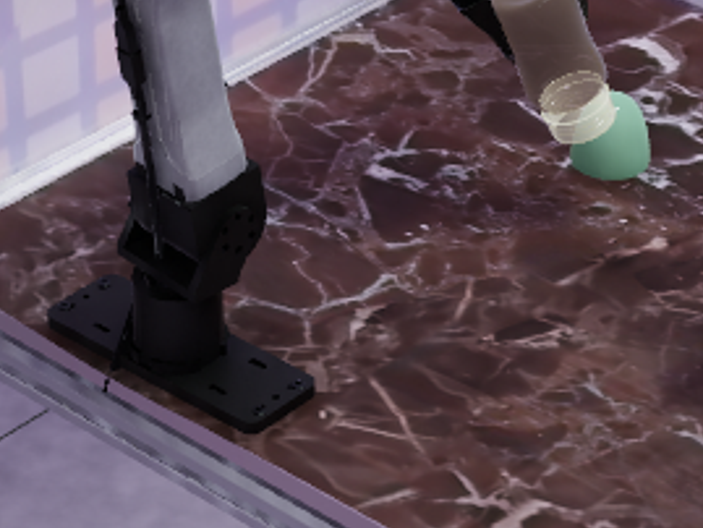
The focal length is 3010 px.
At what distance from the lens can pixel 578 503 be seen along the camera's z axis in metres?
1.951

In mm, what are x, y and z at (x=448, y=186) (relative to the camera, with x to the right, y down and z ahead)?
(73, -58, 2268)

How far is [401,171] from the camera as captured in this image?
2.286 metres

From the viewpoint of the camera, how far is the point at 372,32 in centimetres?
246.4

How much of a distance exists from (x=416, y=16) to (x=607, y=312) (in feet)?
1.464

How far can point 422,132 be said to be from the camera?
2334mm

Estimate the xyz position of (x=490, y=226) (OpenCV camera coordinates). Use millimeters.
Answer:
(102, -28, 2223)

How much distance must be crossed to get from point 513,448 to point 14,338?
0.383m

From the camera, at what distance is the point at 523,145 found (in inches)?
91.29

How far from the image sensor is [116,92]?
2431 mm

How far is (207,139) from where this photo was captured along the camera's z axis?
1.965 m

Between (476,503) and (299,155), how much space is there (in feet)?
1.451

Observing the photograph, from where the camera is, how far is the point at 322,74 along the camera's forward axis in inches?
94.74

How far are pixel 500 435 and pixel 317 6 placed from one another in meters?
0.671
